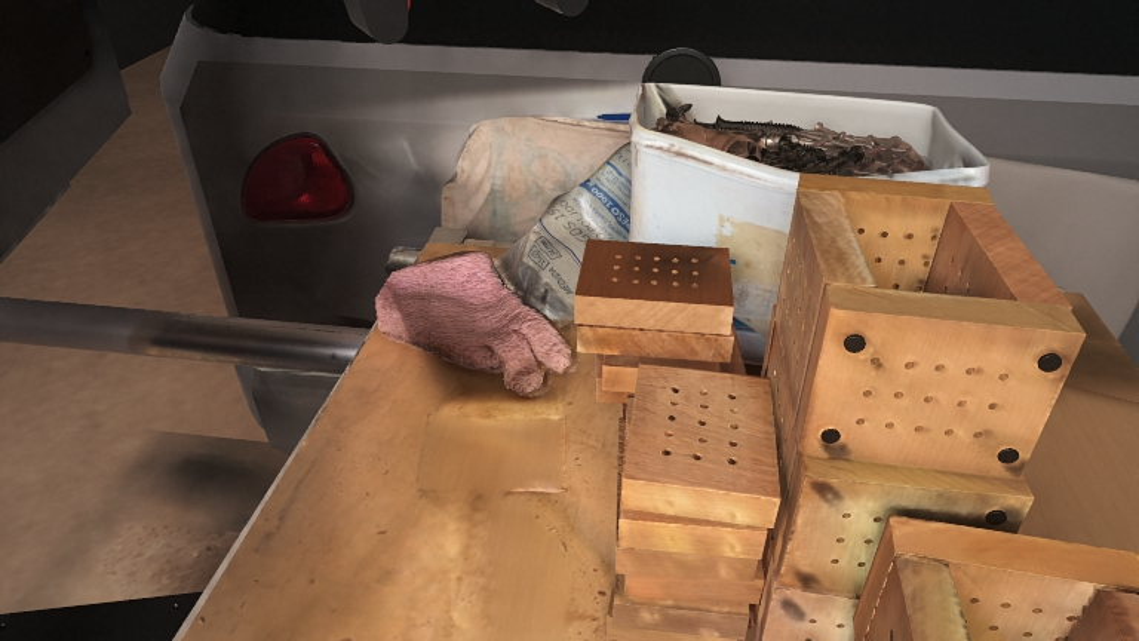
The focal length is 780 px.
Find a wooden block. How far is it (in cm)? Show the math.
Location: (703, 431)
Opposite edges: (629, 434), (776, 453)
Apparent size = √((776 - 629)² + (453 - 434)²) = 148 px
Real size ≈ 6.8 cm
Depth = focal length × real size / apparent size = 780 × 6.8 / 148 = 35.8 cm
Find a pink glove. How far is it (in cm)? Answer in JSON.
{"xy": [438, 313], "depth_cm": 61.7}
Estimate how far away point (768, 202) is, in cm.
47.5
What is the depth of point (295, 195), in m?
0.91
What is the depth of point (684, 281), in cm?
44.5
